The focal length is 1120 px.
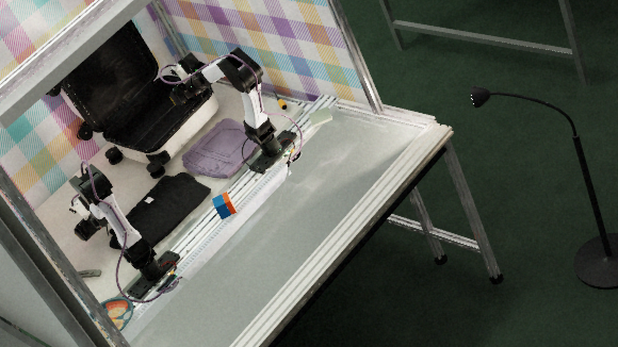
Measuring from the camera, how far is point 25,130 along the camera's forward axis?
160.12 inches

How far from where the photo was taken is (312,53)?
3.891 m

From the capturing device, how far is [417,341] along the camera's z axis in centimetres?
403.4

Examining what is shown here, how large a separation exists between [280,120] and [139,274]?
0.774 m

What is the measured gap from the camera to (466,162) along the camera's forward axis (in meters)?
4.659

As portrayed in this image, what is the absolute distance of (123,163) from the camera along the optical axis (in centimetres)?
417.4

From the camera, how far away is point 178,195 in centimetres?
386.7

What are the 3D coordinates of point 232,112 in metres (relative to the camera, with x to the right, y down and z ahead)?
(-0.284, -0.228, 4.160)

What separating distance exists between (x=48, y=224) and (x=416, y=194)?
1.343 meters

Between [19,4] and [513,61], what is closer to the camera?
[19,4]

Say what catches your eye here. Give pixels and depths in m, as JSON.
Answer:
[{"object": "folded purple trousers", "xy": [204, 153], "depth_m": 3.985}, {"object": "folded black shirt", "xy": [179, 187], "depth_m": 3.896}]

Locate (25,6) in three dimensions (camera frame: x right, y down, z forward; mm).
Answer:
(-1006, -591, 3950)

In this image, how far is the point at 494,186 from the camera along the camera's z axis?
14.718 feet

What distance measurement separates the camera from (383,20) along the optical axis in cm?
569.8

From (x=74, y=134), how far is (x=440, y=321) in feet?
5.048

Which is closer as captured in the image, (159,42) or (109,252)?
(109,252)

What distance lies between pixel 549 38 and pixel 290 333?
186.6 centimetres

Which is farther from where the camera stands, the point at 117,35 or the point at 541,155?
the point at 541,155
